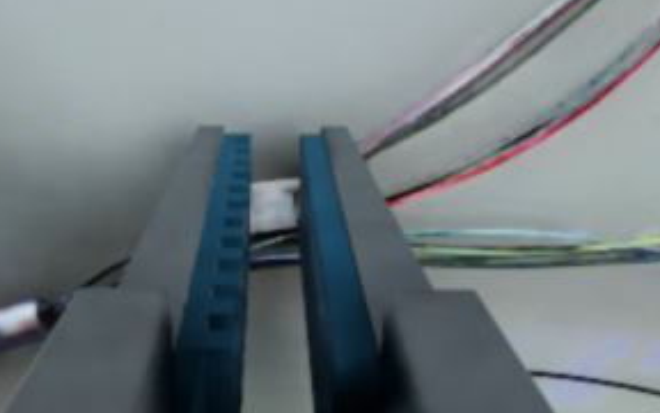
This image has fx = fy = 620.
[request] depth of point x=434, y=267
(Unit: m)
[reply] roughly 0.114 metres
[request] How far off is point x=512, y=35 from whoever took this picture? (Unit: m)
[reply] roughly 0.097 metres
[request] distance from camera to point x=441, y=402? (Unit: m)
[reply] roughly 0.031 metres
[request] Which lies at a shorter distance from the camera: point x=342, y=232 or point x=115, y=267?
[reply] point x=342, y=232
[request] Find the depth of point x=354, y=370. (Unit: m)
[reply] roughly 0.043 metres
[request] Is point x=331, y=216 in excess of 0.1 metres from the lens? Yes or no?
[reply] no
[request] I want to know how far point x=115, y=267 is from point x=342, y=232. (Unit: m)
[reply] roughly 0.057 metres
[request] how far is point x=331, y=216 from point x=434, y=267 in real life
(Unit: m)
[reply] roughly 0.055 metres
